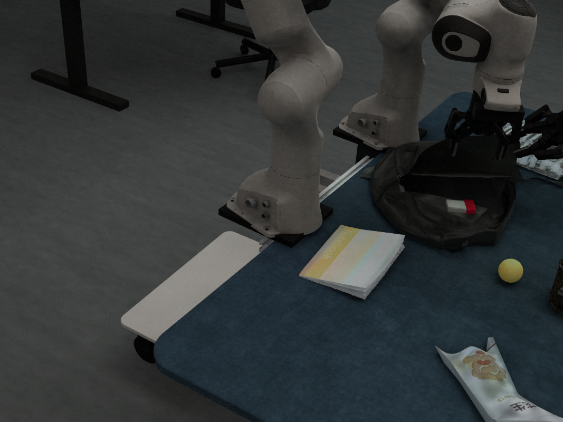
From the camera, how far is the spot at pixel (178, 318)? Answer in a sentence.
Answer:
Relative to the camera, the spot at pixel (178, 318) sits at a depth of 2.26 m.
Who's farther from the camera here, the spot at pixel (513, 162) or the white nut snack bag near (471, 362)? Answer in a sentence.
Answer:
Of the pair the spot at pixel (513, 162) and the white nut snack bag near (471, 362), the one farther out is the spot at pixel (513, 162).
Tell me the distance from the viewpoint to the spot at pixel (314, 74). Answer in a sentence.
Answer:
Looking through the camera, the spot at pixel (314, 74) is about 1.49 m away.
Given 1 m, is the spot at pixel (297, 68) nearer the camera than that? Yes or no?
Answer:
No
